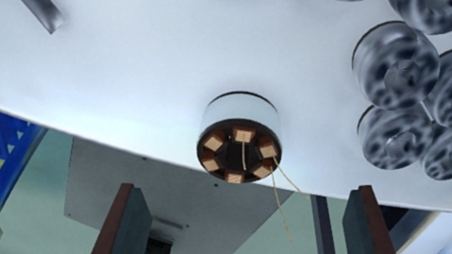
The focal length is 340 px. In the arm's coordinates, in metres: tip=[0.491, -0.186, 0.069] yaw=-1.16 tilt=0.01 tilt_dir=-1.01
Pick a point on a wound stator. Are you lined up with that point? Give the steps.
Wound stator: at (239, 110)
Spot straight below the gripper: (248, 117)
Offset right in the image ≈ -0.003 m
Offset up in the image ≈ 0.016 m
Image right, in the arm's axes = (cos(yaw), sin(yaw)) = (cos(-1.16), sin(-1.16)) = (0.399, -0.917)
Image up, in the arm's axes = (-sin(yaw), cos(yaw)) = (0.917, 0.399)
Move = offset right × image right + offset up × image up = -0.003 × (0.399, -0.917) + 0.016 × (0.917, 0.399) = (0.013, 0.009) m
Target = tip + move = (0.491, -0.186) + (0.013, 0.009) = (0.504, -0.177) m
Length of the move = √(0.013² + 0.009²) = 0.016 m
Lined up (within 0.02 m)? 0.016 < 0.02, so yes
